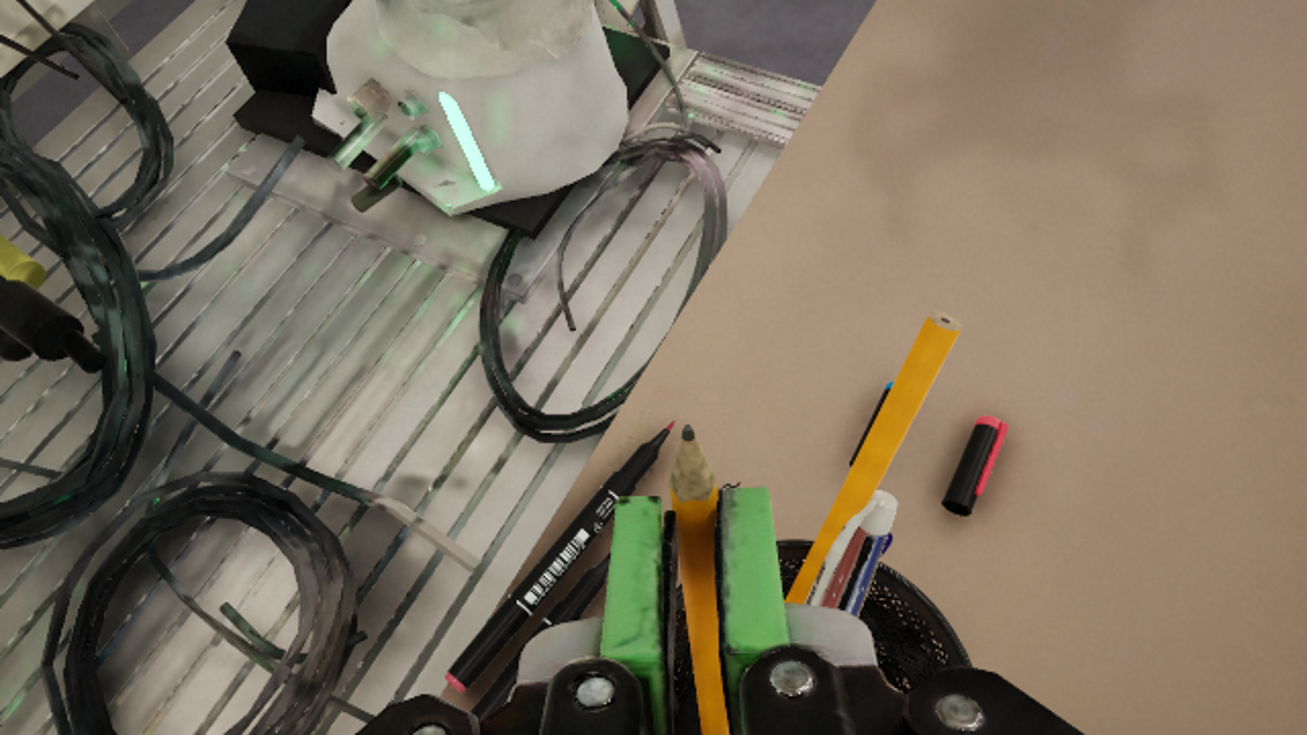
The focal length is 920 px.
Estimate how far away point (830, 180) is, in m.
0.420
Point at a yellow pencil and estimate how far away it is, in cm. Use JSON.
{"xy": [922, 368], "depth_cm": 19.1}
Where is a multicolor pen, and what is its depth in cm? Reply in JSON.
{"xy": [838, 568], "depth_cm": 22.3}
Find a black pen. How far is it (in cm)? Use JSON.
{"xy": [470, 662], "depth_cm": 31.2}
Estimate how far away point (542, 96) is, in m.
0.548
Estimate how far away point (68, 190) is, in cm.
62.9
